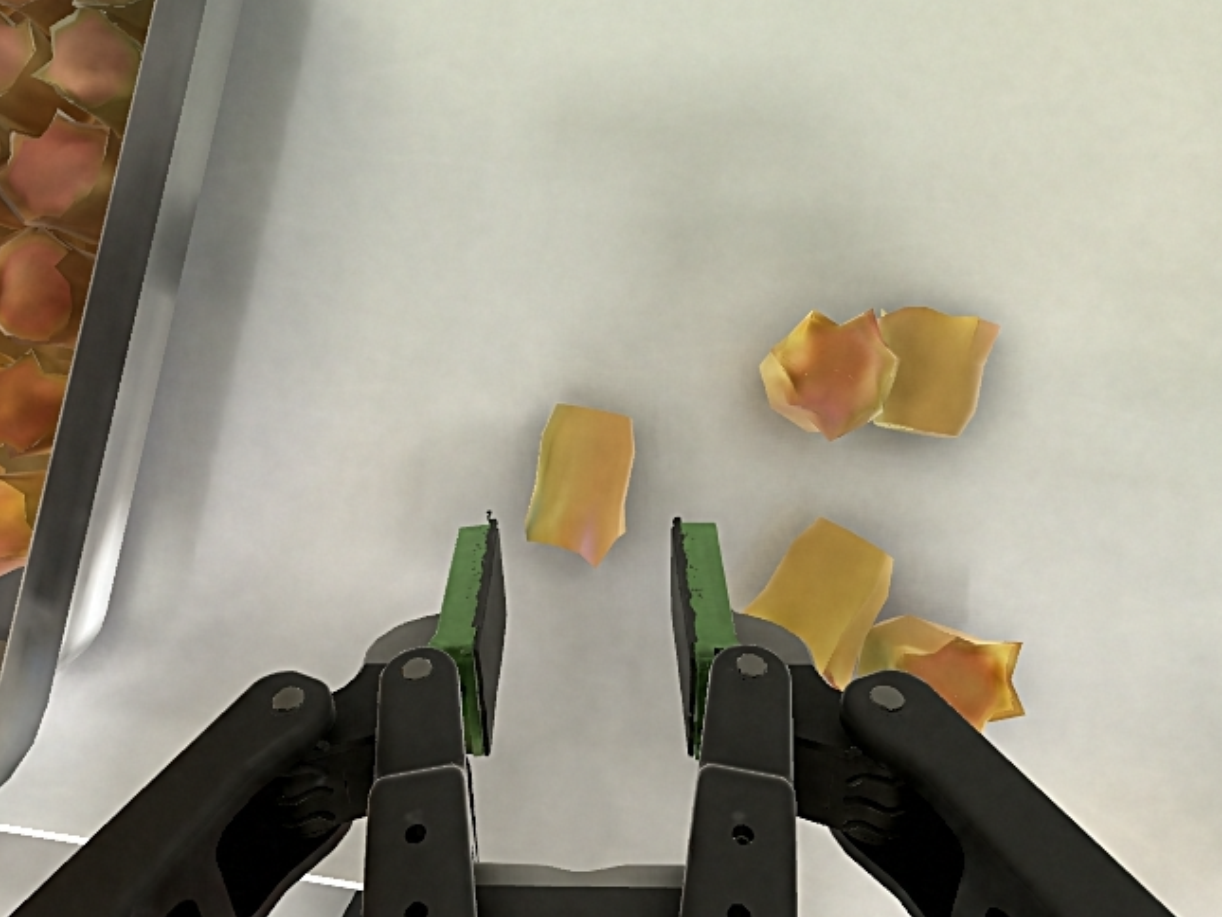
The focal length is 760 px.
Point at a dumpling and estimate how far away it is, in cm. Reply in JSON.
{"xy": [590, 444], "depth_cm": 20.1}
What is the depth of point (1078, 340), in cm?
22.3
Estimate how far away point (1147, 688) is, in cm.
21.7
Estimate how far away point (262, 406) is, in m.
0.231
